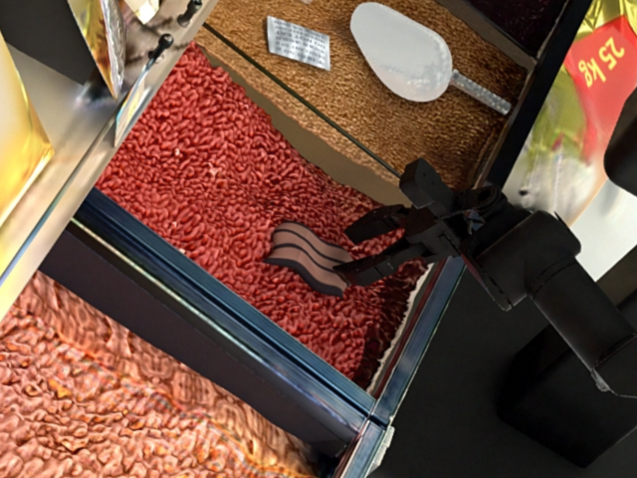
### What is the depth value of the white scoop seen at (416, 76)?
about 3.05 meters

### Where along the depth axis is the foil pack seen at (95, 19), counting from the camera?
about 2.15 meters

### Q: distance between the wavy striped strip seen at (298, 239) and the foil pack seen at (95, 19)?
about 0.74 meters

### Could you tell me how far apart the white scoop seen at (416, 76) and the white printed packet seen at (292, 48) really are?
about 0.20 meters

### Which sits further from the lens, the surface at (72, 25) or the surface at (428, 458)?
the surface at (428, 458)

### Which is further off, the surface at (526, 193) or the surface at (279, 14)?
the surface at (526, 193)

